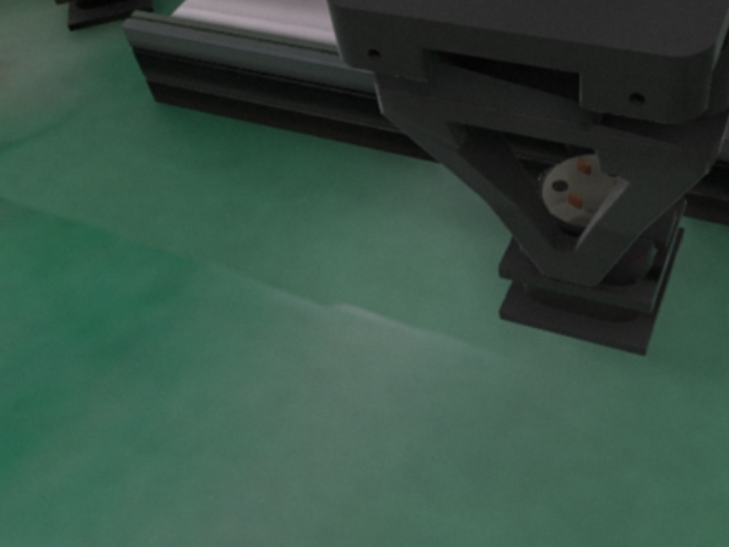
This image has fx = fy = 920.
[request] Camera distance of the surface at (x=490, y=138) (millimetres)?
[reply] 199
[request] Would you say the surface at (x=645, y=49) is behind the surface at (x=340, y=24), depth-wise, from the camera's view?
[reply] no
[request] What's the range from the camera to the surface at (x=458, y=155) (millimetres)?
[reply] 192
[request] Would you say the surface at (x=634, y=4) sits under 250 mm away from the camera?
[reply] yes
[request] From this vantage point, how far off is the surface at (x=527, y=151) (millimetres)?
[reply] 322
